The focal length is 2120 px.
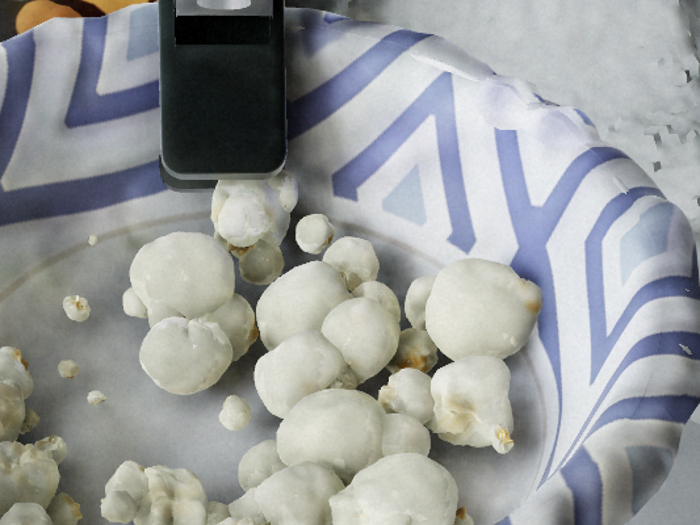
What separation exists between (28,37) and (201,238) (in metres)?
0.05

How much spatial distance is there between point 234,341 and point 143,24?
0.06 m

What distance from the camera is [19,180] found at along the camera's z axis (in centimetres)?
37.2

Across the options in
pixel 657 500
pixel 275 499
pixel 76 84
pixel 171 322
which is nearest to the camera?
pixel 275 499

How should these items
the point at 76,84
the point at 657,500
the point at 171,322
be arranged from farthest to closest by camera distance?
the point at 657,500, the point at 76,84, the point at 171,322

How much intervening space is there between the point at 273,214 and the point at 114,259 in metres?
0.03

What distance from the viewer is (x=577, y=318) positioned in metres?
0.35

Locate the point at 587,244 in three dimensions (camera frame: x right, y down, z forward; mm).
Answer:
(39, -3, 347)

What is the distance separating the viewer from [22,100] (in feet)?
1.21

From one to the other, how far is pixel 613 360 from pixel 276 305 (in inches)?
2.50

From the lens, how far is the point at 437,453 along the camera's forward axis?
13.81 inches

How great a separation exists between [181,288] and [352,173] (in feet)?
0.14

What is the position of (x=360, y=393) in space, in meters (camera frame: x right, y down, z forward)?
(0.002, 0.021, 0.340)

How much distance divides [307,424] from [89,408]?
0.05m

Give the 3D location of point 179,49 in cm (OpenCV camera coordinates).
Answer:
(-3.0, -3.7, 36.7)

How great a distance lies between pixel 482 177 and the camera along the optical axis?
0.37 meters

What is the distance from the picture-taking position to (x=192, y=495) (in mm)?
325

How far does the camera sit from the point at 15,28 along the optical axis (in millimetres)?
473

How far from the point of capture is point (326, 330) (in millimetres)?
350

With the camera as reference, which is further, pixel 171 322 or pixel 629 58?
pixel 629 58

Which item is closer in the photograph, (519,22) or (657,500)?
(657,500)

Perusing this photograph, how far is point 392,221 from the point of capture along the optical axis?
1.249ft

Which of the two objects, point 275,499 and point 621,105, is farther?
point 621,105
